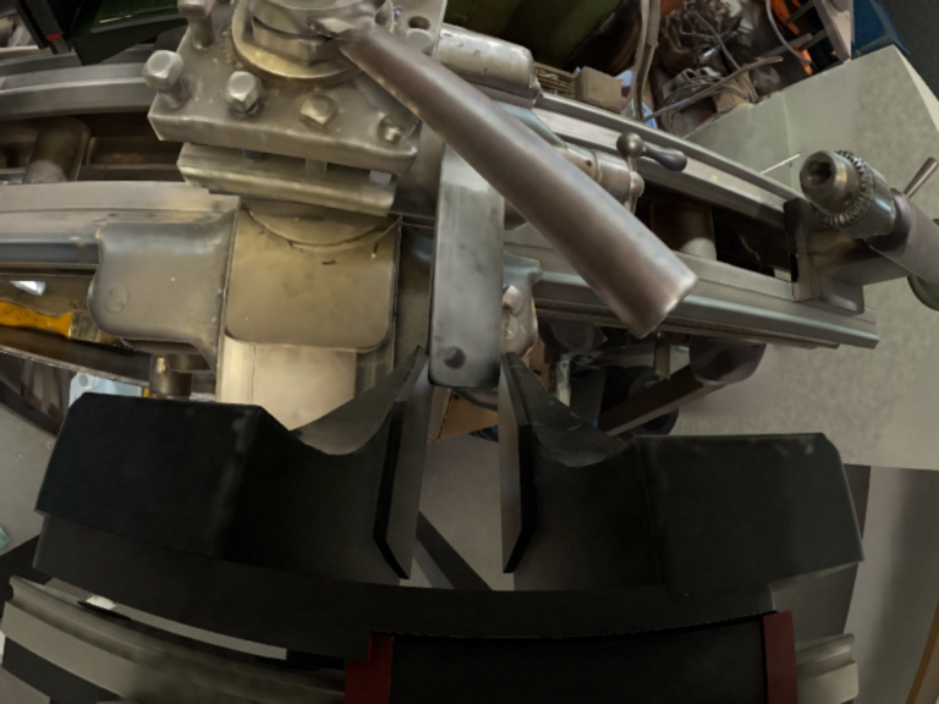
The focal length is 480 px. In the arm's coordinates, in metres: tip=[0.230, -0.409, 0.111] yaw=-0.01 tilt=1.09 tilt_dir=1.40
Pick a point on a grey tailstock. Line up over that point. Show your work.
Grey tailstock: at (883, 245)
Where the gripper would land: (403, 365)
Offset right in the picture ≈ 0.324 m
Offset up in the picture ≈ 0.104 m
Picture right, in the arm's axes = (cos(yaw), sin(yaw)) = (cos(-0.01), sin(-0.01)) = (1.000, -0.010)
Picture up, in the arm's axes = (-sin(yaw), cos(yaw)) = (0.010, 1.000)
Move = offset right × picture right + offset up × picture up = 0.324 × (1.000, -0.010) + 0.104 × (0.010, 1.000) = (0.325, 0.101) m
New position = tip + move = (0.230, -0.409) + (0.325, 0.101) = (0.555, -0.308) m
Length of the move = √(0.325² + 0.101²) = 0.340 m
Already lined up (within 0.02 m)? 0.340 ≥ 0.02, so no
